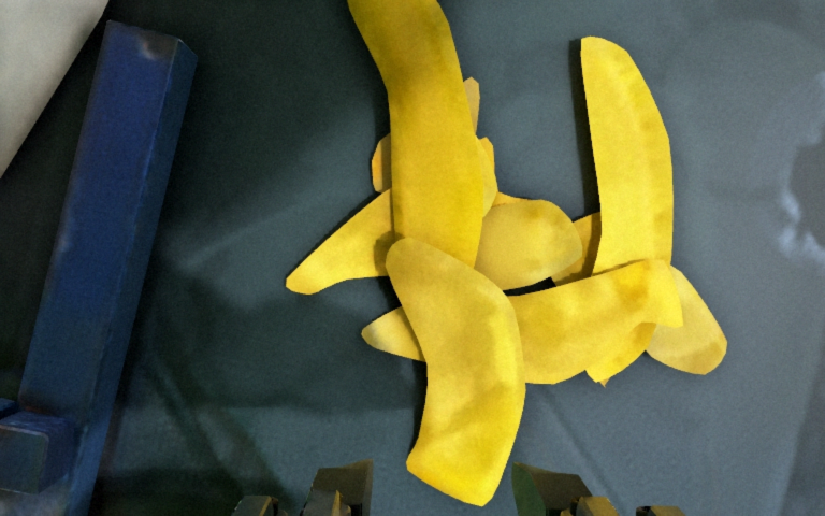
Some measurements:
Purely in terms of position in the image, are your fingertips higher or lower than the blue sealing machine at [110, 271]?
In the image, the fingertips appear lower than the blue sealing machine at [110, 271].

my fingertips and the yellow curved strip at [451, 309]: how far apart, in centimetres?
6.1 cm, roughly.

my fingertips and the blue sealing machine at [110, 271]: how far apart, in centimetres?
12.8 cm, roughly.

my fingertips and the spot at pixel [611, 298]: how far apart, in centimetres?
9.0 cm, roughly.

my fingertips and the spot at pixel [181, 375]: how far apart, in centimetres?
11.4 cm, roughly.

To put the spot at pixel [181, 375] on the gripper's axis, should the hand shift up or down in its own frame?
For pointing at the spot at pixel [181, 375], the required vertical shift in the gripper frame is up.

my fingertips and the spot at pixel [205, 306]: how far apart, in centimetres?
11.4 cm, roughly.

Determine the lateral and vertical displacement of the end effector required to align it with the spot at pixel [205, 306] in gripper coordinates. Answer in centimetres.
Go 8.6 cm to the left and 4.3 cm up.

